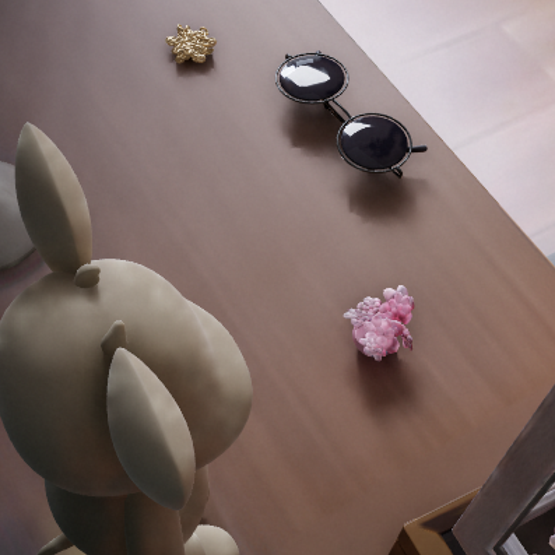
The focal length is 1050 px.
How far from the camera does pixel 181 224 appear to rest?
0.688m

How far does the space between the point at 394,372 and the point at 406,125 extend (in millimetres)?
210

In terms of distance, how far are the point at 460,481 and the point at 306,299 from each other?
150 mm

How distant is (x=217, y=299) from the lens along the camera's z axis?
2.153ft

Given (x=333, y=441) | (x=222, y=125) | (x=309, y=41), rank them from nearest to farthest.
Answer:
1. (x=333, y=441)
2. (x=222, y=125)
3. (x=309, y=41)

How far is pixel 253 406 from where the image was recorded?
24.22 inches

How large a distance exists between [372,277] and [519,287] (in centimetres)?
9.8

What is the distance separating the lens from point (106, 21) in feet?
2.593

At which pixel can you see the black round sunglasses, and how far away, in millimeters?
(372, 134), 719 millimeters

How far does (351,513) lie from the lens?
22.89 inches

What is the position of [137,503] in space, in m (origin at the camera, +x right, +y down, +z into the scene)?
(-0.055, 0.090, 0.413)

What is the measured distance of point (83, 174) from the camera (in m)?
0.704

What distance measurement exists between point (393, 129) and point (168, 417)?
0.451 meters

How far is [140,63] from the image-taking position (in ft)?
2.522

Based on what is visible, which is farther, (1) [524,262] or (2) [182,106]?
(2) [182,106]

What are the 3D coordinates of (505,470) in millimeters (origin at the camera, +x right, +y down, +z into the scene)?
(98, 83, 444)

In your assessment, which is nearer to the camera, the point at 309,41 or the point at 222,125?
the point at 222,125

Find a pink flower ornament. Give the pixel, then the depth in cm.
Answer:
(373,329), 62.8 cm

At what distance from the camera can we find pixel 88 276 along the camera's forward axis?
1.164 ft
